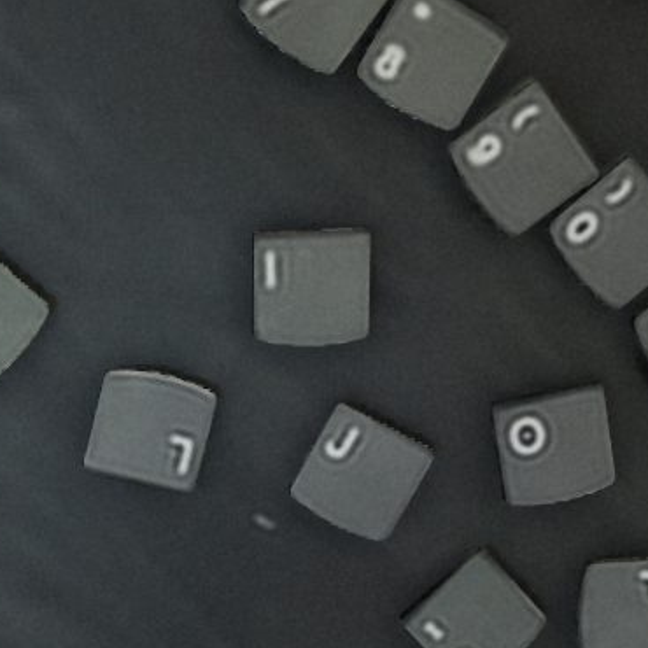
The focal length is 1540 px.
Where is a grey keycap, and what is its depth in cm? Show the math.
Position in the image: (510, 160)
Opposite edges: (470, 197), (568, 125)
Size in pixels = √((568 − 470)² + (197 − 125)²) = 122 px
True size ≈ 1.6 cm
Depth = focal length × true size ÷ size in pixels = 1540 × 1.6 ÷ 122 = 20.2 cm
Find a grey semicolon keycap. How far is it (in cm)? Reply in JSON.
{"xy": [457, 606], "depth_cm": 21.2}
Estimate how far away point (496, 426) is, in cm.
20.7
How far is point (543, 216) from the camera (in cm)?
20.2
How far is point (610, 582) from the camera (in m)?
0.212
